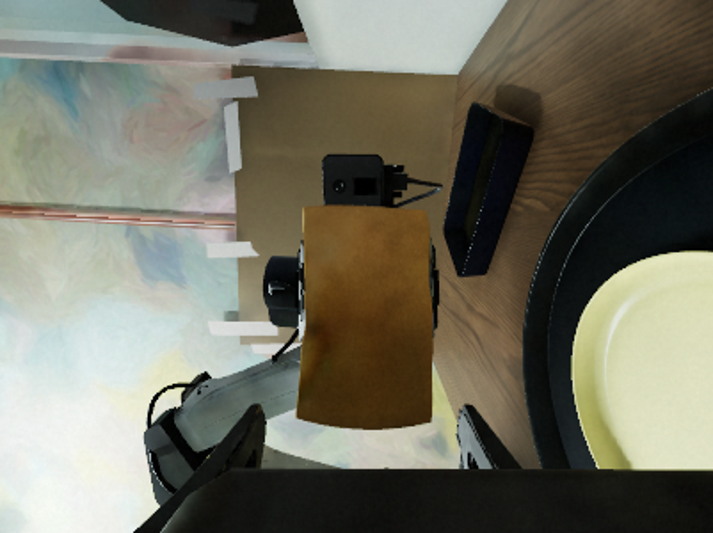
What depth does the camera see the surface at (351, 240) at?

12.8 cm.

camera distance: the surface at (267, 278) less than the rectangular black tray seen at (477, 237)? Answer yes or no.

Yes.

What's the depth to the surface at (473, 134)?

54.4 cm.

Depth estimate for the surface at (676, 166), please.

19.7 cm.

depth from camera for the surface at (420, 254)

12.6 cm.

Estimate the true distance between the rectangular black tray seen at (477, 237) and the surface at (420, 254).

38.3 cm.

How far do you reckon the surface at (651, 192) is from the surface at (473, 134)?

38.0 cm.

Which is the closer of the two, the surface at (568, 176) or the surface at (651, 192)?

The surface at (651, 192).

